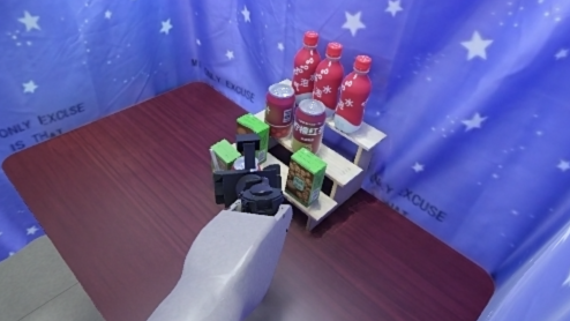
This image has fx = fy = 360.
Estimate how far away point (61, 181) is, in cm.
83.2
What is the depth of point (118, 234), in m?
0.741
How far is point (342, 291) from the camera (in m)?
0.691
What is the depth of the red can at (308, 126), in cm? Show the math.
Actual size: about 6.5 cm
Edge pixels: (293, 124), (324, 128)
Size in the image = sqrt((324 - 293)^2 + (128 - 124)^2) = 31 px
Distance from the camera = focal length * actual size / size in the image = 360 * 6.5 / 31 = 75.5 cm
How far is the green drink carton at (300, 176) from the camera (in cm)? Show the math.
Actual size: about 7.5 cm
Edge pixels: (287, 173), (322, 182)
Size in the image = sqrt((322 - 287)^2 + (182 - 173)^2) = 36 px
Distance from the camera = focal length * actual size / size in the image = 360 * 7.5 / 36 = 75.0 cm
